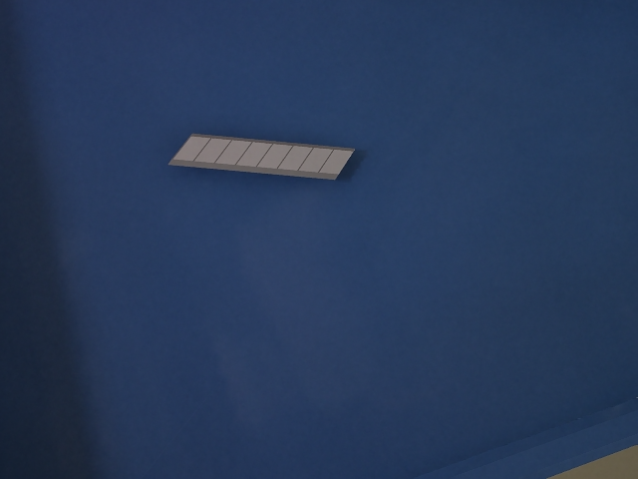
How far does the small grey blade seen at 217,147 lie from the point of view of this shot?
~15.4 centimetres.
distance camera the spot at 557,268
~15.1 centimetres.
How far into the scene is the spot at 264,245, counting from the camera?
~14.7 centimetres.
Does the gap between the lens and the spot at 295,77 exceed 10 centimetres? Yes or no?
Yes.
